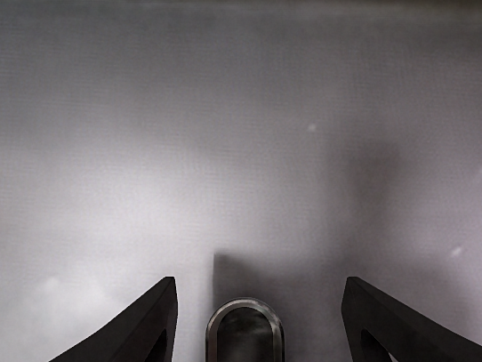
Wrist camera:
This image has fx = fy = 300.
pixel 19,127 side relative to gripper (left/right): left
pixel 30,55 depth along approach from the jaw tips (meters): 0.082
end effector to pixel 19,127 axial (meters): 0.065
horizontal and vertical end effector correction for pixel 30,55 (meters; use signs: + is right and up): -0.102, 0.066
